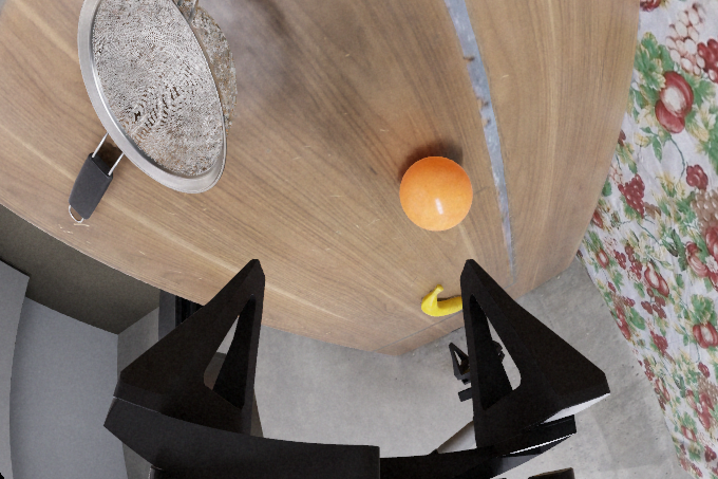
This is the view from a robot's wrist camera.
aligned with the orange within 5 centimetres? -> no
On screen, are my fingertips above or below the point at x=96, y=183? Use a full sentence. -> In the shot, the fingertips are below the point at x=96, y=183.
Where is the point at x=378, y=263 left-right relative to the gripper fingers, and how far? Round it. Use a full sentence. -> The horizontal offset in the image from the tool tip to the point at x=378, y=263 is 2 centimetres right.
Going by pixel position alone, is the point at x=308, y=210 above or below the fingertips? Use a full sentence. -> The point at x=308, y=210 appears above the fingertips in the picture.
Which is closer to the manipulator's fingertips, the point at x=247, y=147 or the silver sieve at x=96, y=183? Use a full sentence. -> Between the point at x=247, y=147 and the silver sieve, the end effector is closest to the point at x=247, y=147.
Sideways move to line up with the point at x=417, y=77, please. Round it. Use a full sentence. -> The arm's lateral step to align the jaws with the point at x=417, y=77 is 5 centimetres right.
